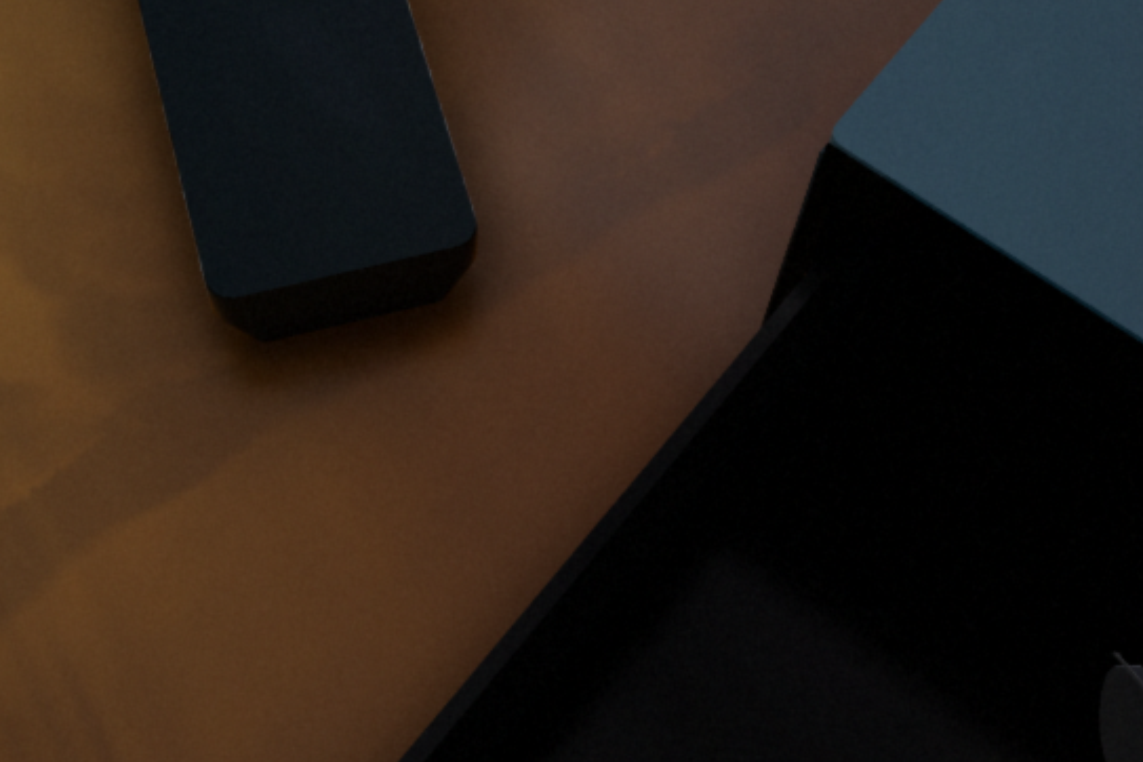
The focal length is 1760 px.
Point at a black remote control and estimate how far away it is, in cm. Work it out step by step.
Pixel: (318, 59)
Edges: (153, 71), (410, 9)
Apparent span = √((410 - 153)² + (71 - 9)²) = 264 px
Physical span ≈ 3.7 cm
Distance = focal length × physical span / apparent span = 1760 × 3.7 / 264 = 24.7 cm
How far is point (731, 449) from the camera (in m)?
0.219
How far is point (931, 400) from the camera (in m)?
0.236
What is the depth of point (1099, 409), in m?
0.235
